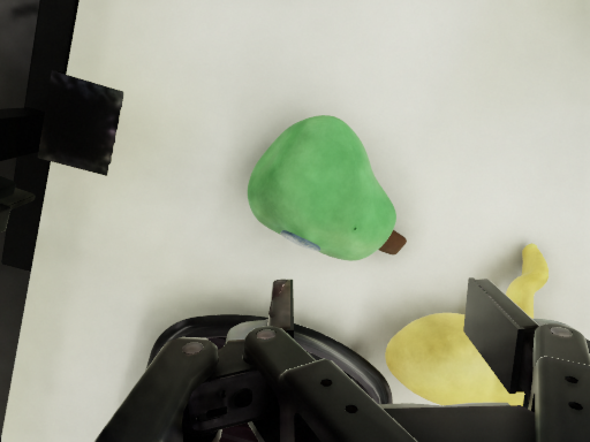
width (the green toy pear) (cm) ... 6.2
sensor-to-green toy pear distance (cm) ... 21.3
